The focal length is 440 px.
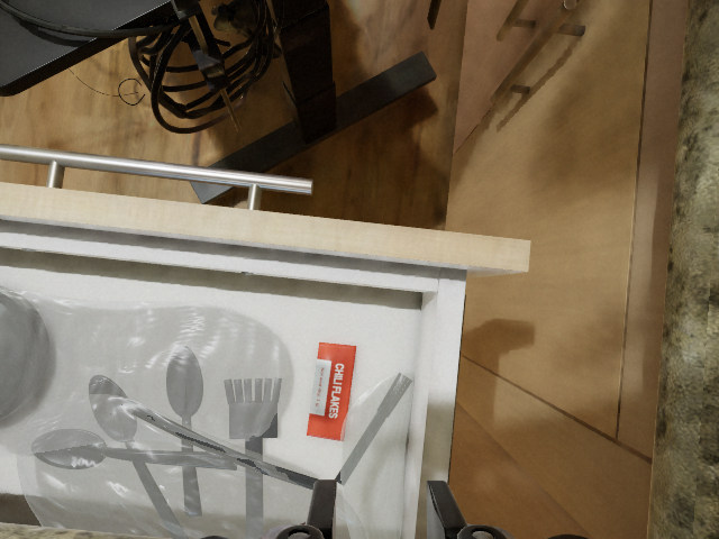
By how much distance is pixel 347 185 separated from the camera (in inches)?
42.01

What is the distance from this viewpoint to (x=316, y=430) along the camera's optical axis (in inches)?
12.63

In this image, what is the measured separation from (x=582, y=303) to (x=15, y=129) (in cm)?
125.8

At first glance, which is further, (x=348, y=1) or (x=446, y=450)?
(x=348, y=1)

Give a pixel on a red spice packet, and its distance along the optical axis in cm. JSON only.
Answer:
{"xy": [329, 363], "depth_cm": 32.2}

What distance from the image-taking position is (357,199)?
1066mm

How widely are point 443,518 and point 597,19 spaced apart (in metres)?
0.455

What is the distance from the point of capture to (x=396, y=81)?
100.6cm

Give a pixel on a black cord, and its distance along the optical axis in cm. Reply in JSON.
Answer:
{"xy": [94, 32], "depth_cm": 31.3}

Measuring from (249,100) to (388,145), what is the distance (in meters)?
0.350

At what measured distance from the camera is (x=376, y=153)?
1.073 m

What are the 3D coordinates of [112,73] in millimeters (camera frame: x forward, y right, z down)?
(1060, -590, -469)

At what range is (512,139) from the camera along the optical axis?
1.954 ft

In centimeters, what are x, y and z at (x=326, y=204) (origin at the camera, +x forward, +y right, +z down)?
(106.3, -7.9, -15.5)

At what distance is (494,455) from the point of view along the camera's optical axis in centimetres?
48.6

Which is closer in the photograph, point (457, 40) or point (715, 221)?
point (715, 221)

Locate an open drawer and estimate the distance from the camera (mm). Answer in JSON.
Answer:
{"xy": [199, 246], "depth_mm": 276}

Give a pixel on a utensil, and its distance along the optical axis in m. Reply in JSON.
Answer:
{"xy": [388, 411], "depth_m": 0.319}

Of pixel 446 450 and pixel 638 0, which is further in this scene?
pixel 638 0

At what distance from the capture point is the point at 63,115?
105.2 centimetres

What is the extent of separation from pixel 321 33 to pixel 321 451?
0.541 meters
